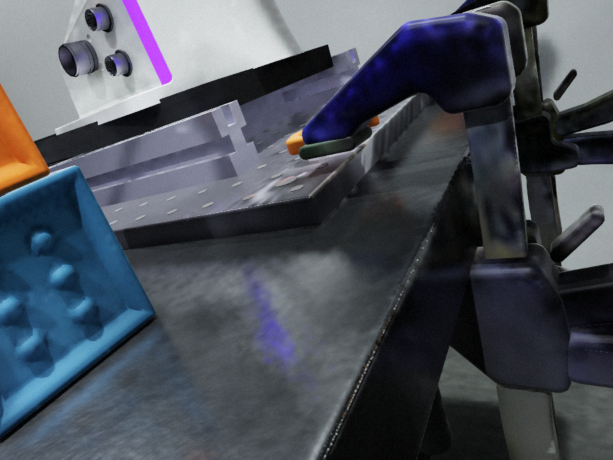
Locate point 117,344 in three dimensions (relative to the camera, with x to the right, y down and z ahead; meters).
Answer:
(-0.058, 0.035, 0.134)

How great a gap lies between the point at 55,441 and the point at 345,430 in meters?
0.07

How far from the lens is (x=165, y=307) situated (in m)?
0.15

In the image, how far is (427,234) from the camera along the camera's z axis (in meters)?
0.14

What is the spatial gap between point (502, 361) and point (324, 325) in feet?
0.37

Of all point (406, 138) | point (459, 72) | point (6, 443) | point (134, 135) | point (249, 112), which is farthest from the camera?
point (249, 112)

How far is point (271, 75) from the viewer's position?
12.19 inches

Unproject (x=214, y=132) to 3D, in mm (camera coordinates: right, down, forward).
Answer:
(-51, -53, 241)

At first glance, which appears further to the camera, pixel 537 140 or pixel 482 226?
pixel 537 140

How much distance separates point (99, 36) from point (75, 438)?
11.46 inches

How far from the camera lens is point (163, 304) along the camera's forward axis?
0.502 feet

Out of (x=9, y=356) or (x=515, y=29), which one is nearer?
(x=9, y=356)

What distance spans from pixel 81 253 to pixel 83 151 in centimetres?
24.1

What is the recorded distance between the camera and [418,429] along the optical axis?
0.371ft

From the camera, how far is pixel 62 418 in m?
0.11

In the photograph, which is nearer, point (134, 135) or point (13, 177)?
point (13, 177)

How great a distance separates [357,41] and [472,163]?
1.17m

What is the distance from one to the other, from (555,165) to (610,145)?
4.4 centimetres

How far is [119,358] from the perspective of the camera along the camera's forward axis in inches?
5.05

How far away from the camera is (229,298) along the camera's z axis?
14.0cm

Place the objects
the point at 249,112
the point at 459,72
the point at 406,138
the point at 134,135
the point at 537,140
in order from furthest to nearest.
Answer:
the point at 249,112 > the point at 537,140 > the point at 134,135 > the point at 406,138 > the point at 459,72

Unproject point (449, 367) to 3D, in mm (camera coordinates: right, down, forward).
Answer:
(355, 341, 1132)

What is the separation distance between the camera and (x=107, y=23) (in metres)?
0.29
